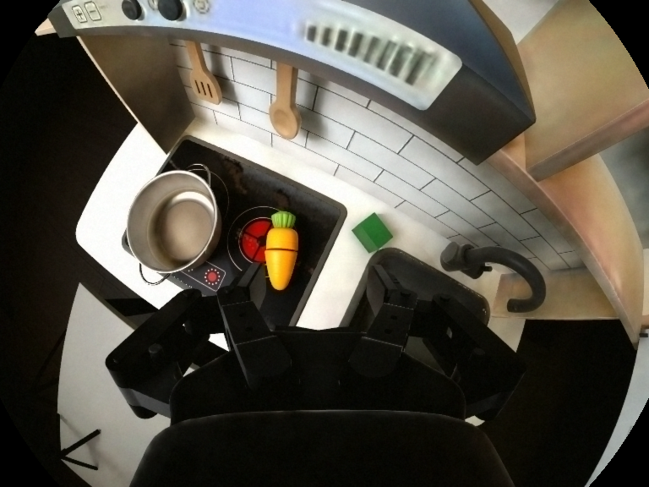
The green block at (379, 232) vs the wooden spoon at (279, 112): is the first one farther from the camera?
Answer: Yes.
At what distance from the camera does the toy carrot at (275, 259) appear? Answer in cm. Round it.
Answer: ~27cm.
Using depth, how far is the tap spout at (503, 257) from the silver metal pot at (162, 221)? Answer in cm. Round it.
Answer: ~43cm.
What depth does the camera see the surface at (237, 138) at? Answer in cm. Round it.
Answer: ~33cm.
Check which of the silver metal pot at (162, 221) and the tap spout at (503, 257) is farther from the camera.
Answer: The silver metal pot.
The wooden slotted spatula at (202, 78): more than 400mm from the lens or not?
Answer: No.
